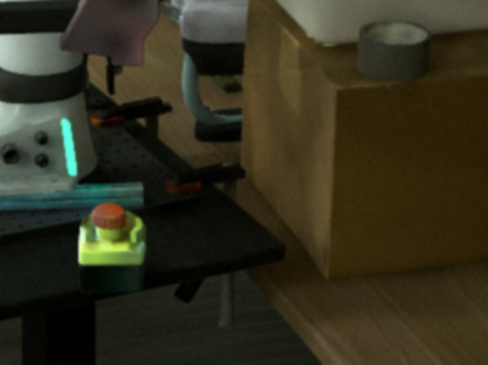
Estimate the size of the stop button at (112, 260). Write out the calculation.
Physical size ≈ 10.3 cm
Edges: (112, 204), (112, 292)
Apparent size = 292 - 204 = 88 px
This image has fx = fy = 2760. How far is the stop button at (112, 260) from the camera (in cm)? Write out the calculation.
Distance = focal length * physical size / apparent size = 2760 * 10.3 / 88 = 323.0 cm
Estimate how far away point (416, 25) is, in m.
3.41
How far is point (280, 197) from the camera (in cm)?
361.8
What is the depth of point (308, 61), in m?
3.46
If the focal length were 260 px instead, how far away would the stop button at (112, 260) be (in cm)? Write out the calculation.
Distance = focal length * physical size / apparent size = 260 * 10.3 / 88 = 30.4 cm
